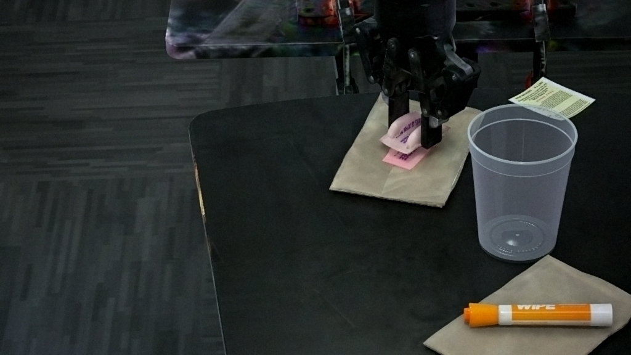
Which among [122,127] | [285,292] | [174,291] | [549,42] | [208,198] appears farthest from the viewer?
[122,127]

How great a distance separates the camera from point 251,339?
1.45 m

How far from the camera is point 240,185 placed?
1.63 meters

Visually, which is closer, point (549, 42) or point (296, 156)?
point (296, 156)

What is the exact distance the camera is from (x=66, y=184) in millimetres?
3407

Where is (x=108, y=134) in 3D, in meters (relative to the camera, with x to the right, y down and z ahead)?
(-0.415, -0.086, 3.541)

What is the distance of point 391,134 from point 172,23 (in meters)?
0.39

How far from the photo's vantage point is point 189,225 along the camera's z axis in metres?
3.28

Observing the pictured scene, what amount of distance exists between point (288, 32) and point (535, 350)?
0.61m

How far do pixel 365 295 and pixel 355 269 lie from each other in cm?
3.7

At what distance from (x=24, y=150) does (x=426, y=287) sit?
212.3 centimetres

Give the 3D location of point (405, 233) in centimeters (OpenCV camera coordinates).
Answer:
(8.0, 5.0, 156.4)

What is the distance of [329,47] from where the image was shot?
6.229 ft

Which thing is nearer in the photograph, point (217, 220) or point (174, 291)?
point (217, 220)

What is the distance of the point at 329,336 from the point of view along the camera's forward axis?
1.45 metres

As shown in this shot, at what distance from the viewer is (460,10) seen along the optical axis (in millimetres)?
1923

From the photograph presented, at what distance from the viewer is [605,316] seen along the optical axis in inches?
56.57

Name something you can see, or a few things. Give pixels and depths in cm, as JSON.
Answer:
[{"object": "orange marker", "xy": [528, 312], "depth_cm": 144.1}, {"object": "tan paper", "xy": [368, 175], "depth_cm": 163.0}, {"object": "pink packet", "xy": [404, 138], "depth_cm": 165.2}, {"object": "clear cup", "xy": [528, 224], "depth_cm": 149.5}]
